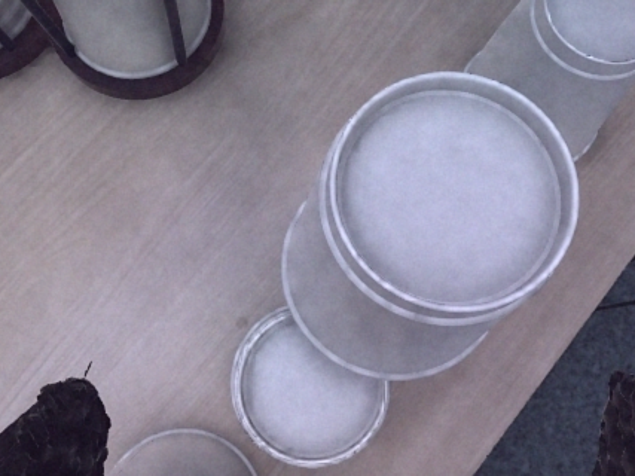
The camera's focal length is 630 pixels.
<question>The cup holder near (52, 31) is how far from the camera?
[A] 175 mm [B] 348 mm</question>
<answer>[B] 348 mm</answer>
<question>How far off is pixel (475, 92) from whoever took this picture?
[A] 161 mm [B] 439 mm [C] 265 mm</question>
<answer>[A] 161 mm</answer>
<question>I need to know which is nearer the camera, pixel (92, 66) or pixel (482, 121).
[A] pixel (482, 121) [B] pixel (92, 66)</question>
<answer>[A] pixel (482, 121)</answer>
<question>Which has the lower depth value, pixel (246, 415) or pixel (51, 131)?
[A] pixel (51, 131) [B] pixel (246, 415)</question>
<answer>[B] pixel (246, 415)</answer>
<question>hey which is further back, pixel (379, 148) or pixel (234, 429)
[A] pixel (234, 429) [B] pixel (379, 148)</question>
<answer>[A] pixel (234, 429)</answer>
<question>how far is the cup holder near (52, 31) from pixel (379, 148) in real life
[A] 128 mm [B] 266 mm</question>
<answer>[B] 266 mm</answer>
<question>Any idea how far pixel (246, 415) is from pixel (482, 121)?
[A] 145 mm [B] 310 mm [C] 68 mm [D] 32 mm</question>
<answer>[A] 145 mm</answer>
